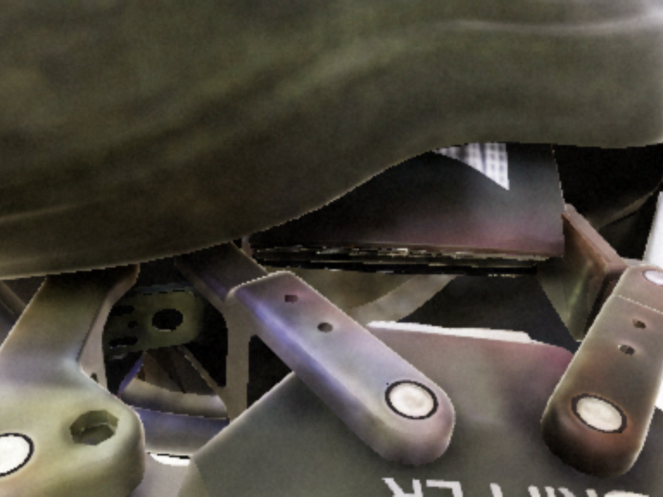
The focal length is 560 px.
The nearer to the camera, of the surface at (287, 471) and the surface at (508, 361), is the surface at (287, 471).
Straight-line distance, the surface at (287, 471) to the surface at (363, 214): 87 millimeters.
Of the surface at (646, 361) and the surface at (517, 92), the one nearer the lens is the surface at (646, 361).
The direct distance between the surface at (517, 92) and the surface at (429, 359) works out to 67 millimeters.
